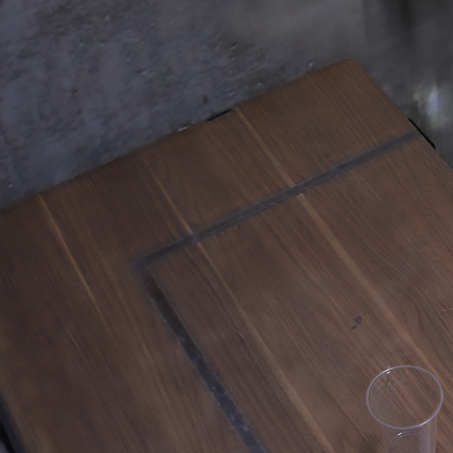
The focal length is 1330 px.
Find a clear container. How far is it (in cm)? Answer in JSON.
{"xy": [408, 409], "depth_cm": 169.7}
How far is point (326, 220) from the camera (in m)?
1.981
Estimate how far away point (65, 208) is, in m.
2.052
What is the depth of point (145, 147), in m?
2.123
